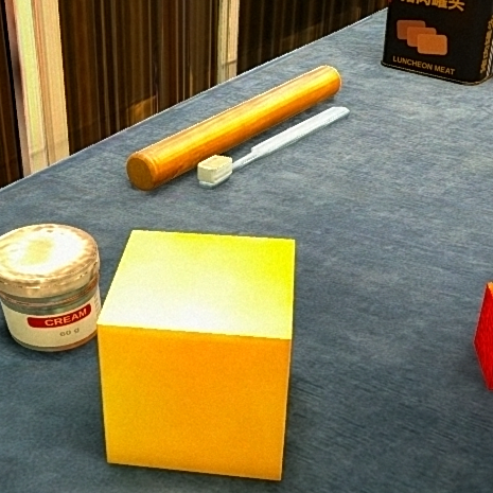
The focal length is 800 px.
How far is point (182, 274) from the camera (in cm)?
31.4
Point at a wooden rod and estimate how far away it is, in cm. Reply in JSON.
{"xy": [304, 92], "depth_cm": 63.2}
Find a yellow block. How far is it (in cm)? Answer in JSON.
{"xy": [194, 292], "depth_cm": 30.2}
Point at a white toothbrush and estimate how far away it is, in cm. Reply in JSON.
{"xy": [221, 166], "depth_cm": 52.8}
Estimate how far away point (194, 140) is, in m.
0.547
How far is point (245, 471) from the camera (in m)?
0.312
